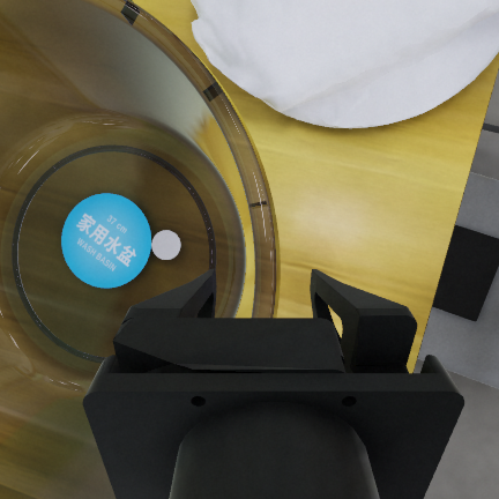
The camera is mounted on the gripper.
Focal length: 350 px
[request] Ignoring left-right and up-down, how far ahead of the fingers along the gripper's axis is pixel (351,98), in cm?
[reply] 16.5 cm
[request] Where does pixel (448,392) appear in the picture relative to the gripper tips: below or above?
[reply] Below
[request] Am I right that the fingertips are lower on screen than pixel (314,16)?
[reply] Yes
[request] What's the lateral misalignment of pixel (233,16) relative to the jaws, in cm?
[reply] 2.1 cm left
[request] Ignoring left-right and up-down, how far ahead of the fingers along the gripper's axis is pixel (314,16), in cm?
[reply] 14.6 cm
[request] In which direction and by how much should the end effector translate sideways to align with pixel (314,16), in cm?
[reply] 4.0 cm right
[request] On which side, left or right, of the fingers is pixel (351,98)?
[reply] Right
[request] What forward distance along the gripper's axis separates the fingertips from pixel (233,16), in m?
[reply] 0.158 m
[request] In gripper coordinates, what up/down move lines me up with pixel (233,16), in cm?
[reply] 13.7 cm up
